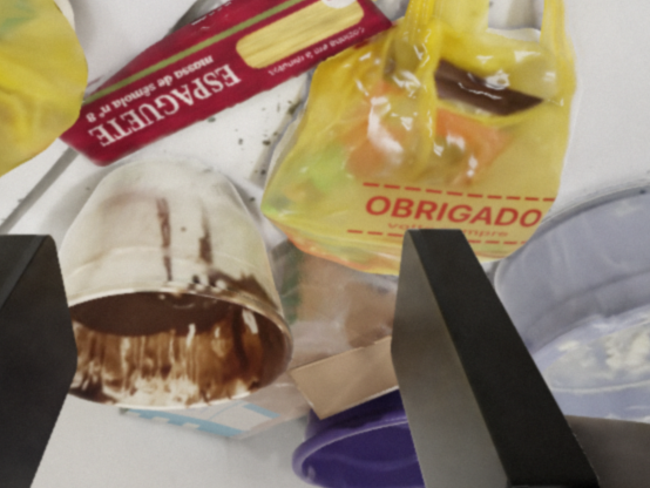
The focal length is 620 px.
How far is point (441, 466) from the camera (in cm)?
6.2
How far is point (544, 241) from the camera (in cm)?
62.4
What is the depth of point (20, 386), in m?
0.066
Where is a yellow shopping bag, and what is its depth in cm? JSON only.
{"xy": [398, 115], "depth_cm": 44.7}
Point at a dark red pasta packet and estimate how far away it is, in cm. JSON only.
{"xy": [254, 28], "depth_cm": 43.0}
